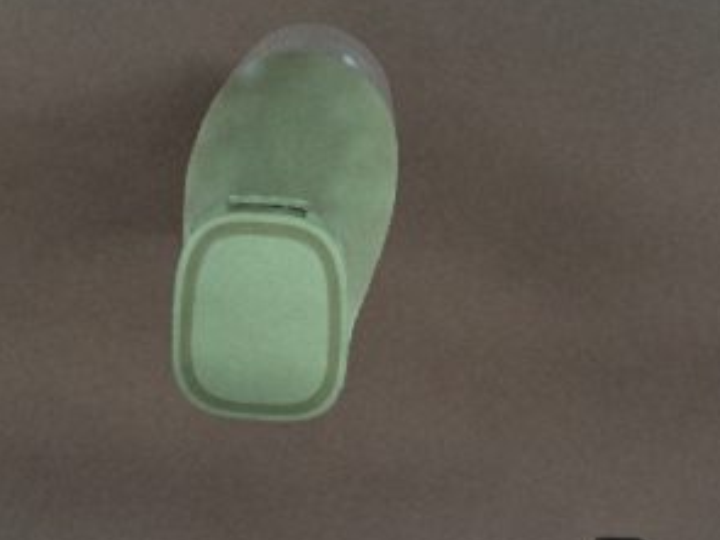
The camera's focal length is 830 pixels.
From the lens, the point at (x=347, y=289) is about 7 inches away.
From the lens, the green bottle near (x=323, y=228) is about 7 inches away.
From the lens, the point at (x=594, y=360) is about 18 inches away.
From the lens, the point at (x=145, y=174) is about 16 inches away.
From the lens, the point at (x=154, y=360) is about 18 inches away.
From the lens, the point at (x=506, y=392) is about 18 inches away.
